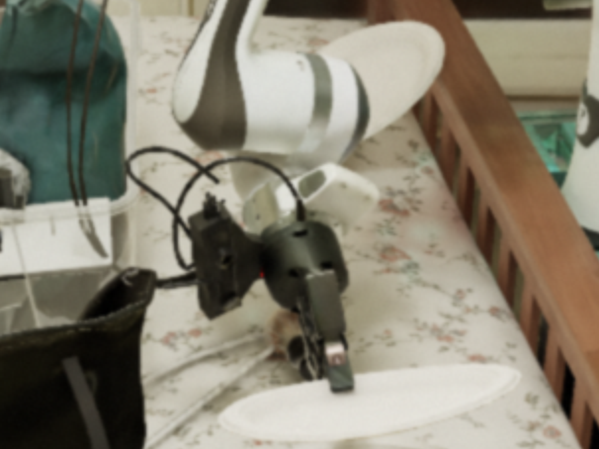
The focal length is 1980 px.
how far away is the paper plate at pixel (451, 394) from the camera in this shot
5.5ft
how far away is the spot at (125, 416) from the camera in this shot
5.3ft
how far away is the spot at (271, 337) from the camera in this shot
6.8ft
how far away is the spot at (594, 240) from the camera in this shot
6.9ft
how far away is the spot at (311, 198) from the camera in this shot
6.0ft
